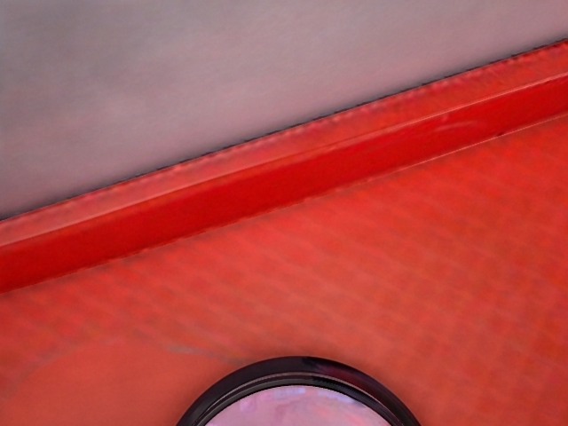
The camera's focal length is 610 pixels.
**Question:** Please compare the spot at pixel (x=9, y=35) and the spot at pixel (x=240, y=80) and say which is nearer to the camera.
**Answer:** the spot at pixel (x=9, y=35)

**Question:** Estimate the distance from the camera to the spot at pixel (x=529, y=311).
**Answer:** about 20 centimetres

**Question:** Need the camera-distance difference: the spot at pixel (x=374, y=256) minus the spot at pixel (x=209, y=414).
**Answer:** about 4 centimetres

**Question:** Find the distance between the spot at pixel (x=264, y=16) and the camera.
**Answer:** about 14 centimetres

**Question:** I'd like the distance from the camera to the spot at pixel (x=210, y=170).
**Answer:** about 20 centimetres

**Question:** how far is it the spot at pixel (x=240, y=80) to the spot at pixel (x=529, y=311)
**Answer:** about 12 centimetres

